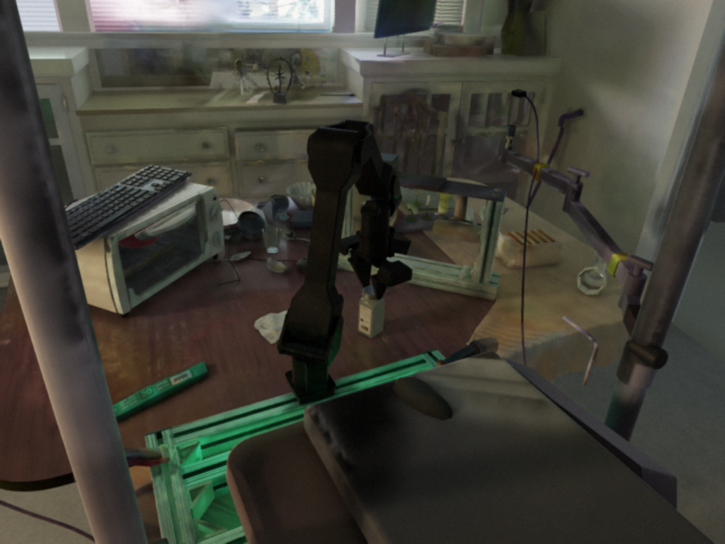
Prompt: quick q: the chair at (x=401, y=98) under 20 feet from the cam? True or false?
Response: true

Prompt: what depth is the black keyboard at (x=125, y=205) at
(in feet) Write numbers in words.
Response: four feet

Prompt: The white toaster oven at (x=175, y=241) is how far from the camera? (in feet) Write numbers in words.
Response: four feet

